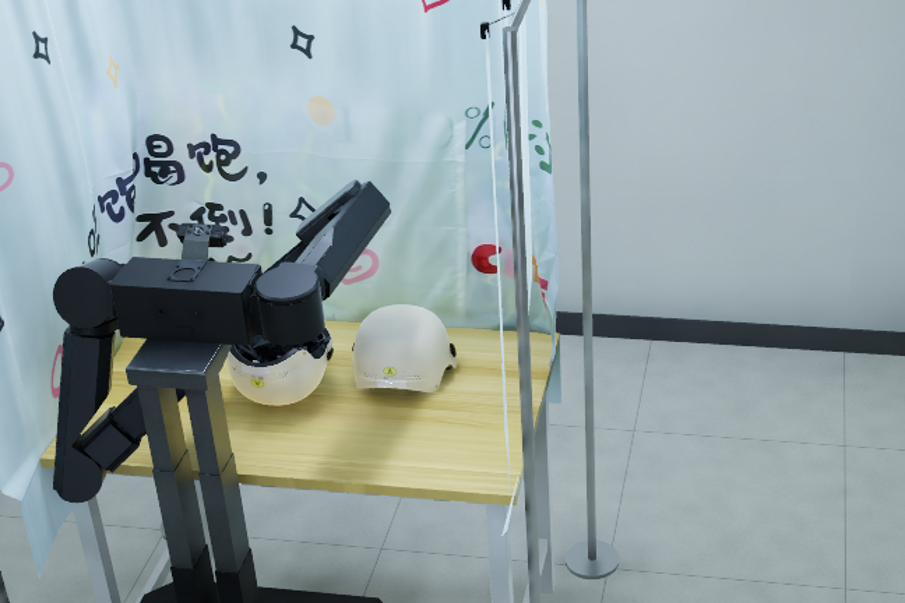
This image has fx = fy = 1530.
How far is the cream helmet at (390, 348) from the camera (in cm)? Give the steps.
Real size ≈ 22.7 cm
Edges: (351, 348), (454, 348)
Size in the image = 454 - 351 = 103 px
Distance = focal length × real size / size in the image = 1530 × 22.7 / 103 = 337.2 cm
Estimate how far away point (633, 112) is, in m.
4.462
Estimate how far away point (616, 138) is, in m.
4.515
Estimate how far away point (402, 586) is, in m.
3.904
